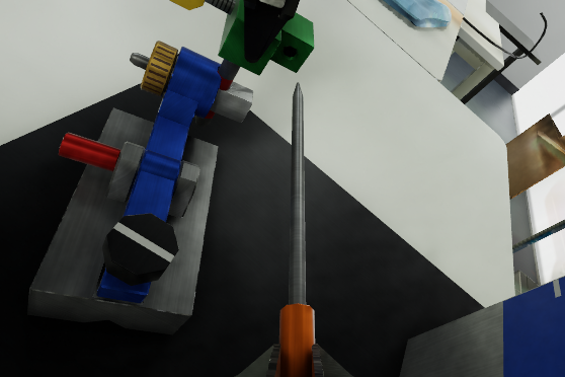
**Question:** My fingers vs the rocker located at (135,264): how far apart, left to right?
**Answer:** Left by 2.3 inches.

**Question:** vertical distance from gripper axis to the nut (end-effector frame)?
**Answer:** Up by 4.0 inches.

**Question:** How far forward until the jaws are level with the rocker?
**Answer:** 1.1 inches.

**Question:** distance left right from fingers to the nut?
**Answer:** Left by 2.9 inches.

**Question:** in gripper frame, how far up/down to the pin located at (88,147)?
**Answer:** Up by 2.4 inches.

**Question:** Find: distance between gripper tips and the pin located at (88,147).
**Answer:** 5.3 inches.

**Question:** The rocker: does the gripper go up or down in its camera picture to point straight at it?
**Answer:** Up.

